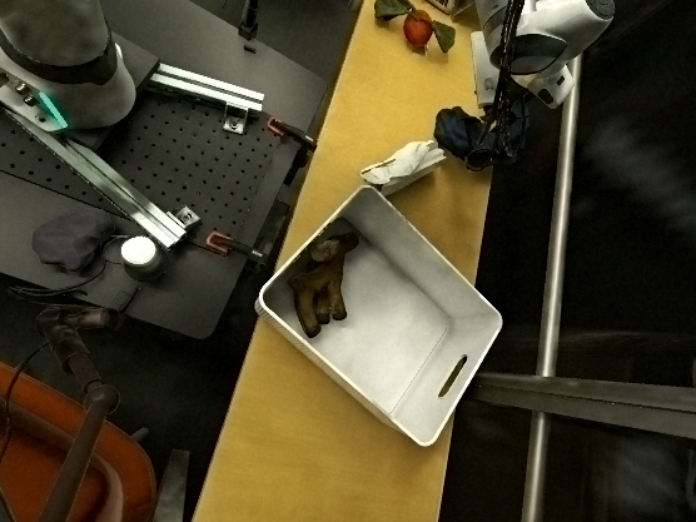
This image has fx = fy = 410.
Seen from the camera, the spot at pixel column 74, row 115 lies at a depth of 25.8 in.
Between the spot at pixel column 302, row 281 and the red plush toy at column 421, row 25, the one that comes first in depth is the spot at pixel column 302, row 281.
Of the spot at pixel column 445, row 366 and the cup at column 150, row 261, the lower depth value goes to the cup at column 150, row 261.
Of the brown plush animal at column 334, row 252 and the spot at pixel column 26, row 40, the shallower in depth is the spot at pixel column 26, row 40.
